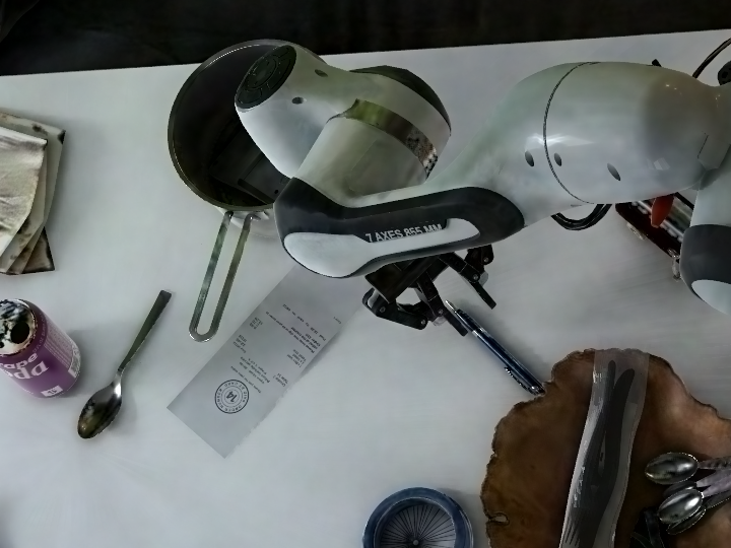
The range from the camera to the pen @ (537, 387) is 9.5 feet.
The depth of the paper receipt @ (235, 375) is 9.8 feet.
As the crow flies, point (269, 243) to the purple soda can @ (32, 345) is 0.8 feet.
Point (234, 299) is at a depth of 9.9 feet.
